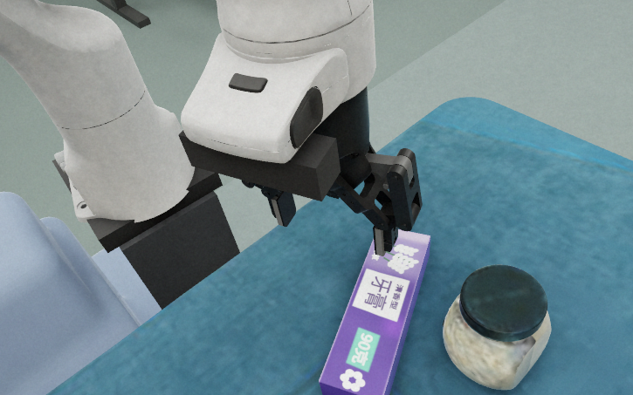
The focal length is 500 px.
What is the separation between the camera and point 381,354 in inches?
17.67

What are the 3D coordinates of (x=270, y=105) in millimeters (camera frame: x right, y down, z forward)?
(-23, -46, 249)

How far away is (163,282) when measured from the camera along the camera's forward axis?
0.701m

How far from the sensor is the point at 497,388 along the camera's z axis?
43.4 centimetres

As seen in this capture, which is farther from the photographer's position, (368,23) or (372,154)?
(372,154)

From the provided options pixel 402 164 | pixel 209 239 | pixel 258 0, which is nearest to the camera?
pixel 258 0

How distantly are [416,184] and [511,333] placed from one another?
0.147 m

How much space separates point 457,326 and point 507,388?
72 millimetres

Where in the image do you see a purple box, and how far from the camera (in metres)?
(379, 282), 0.501 metres

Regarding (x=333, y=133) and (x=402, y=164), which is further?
(x=402, y=164)

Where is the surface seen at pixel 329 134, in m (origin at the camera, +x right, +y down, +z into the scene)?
(0.008, -0.039, 0.306)

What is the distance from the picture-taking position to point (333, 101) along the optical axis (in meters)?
0.274

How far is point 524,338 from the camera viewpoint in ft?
1.304

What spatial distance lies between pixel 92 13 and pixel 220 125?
0.357 meters

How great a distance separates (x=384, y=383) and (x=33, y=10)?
457mm

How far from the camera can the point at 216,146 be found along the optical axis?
261 mm

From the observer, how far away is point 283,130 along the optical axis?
0.242 metres

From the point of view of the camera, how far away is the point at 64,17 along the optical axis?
1.600ft
